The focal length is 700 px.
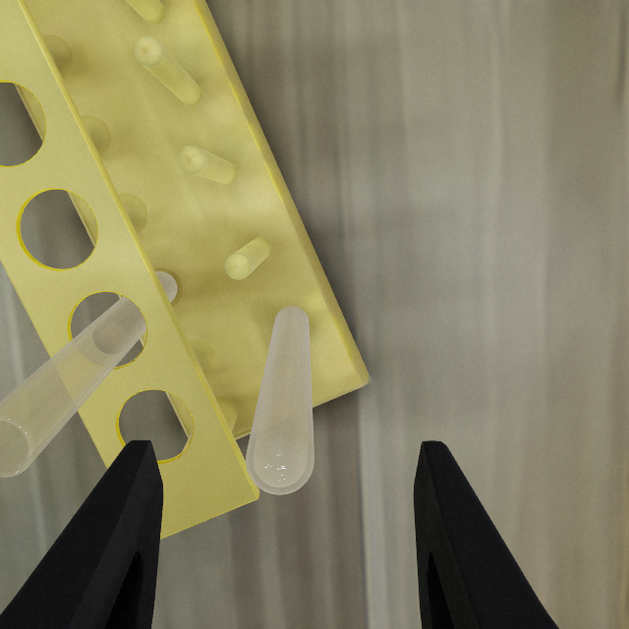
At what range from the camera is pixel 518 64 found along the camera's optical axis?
0.895ft

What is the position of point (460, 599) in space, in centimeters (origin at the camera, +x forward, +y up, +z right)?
(7.8, -3.2, 1.6)

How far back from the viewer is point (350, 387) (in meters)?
0.284

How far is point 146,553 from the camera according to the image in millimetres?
99

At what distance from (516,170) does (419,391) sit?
0.323 ft

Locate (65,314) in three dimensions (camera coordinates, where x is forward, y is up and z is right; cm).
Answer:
(20.3, 0.0, -7.2)

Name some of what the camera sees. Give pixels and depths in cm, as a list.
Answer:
- clear test tube (28, 436): 13.9 cm
- translucent test tube (284, 403): 15.3 cm

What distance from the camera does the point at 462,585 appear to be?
0.252 ft

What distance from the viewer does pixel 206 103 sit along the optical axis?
0.266 m

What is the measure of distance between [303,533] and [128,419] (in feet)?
0.298

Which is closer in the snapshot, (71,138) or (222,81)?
(71,138)

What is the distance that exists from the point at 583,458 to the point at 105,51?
0.254m

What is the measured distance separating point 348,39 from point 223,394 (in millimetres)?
148

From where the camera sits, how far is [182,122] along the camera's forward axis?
0.876 feet

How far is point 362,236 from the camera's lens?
0.285 m

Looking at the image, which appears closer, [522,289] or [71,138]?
[71,138]

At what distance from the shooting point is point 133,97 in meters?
0.265
